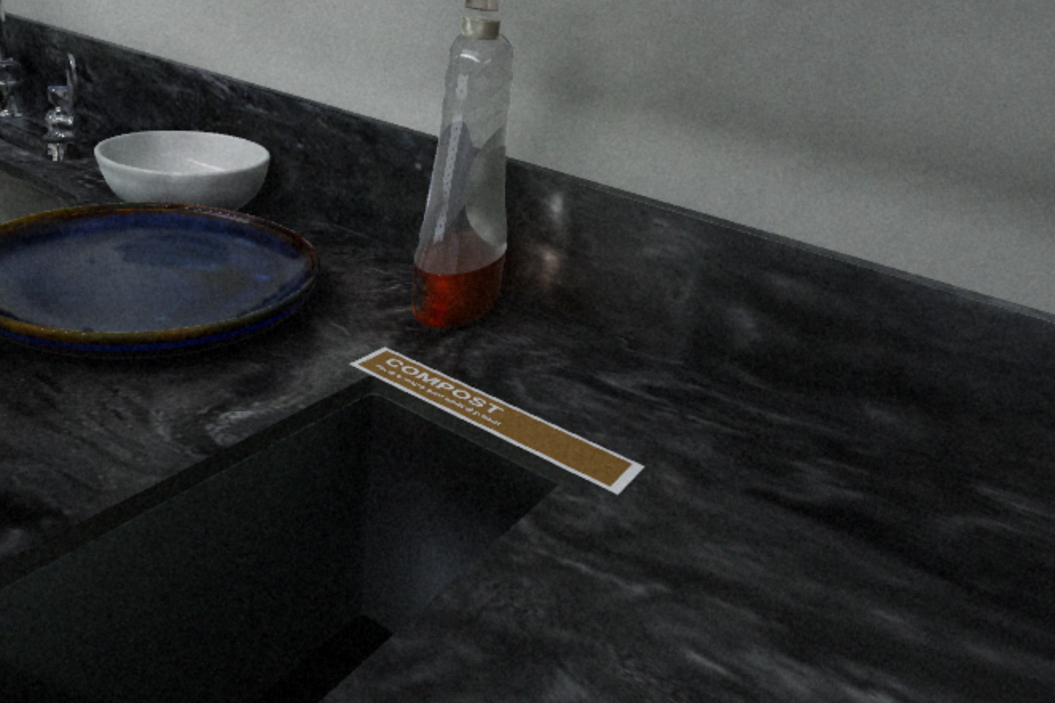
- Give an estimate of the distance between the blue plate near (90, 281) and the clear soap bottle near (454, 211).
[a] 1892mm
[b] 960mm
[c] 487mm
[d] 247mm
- d
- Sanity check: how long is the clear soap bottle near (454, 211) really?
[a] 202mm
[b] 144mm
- a
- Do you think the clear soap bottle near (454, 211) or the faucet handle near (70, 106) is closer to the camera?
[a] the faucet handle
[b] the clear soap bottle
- b
